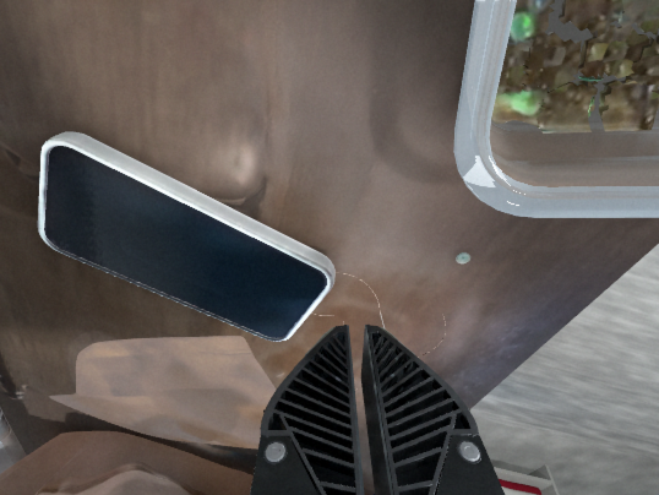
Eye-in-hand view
The white-edged phone length? Reply in plain English.
Answer: The maximum extent of the white-edged phone is roughly 15.9 cm.
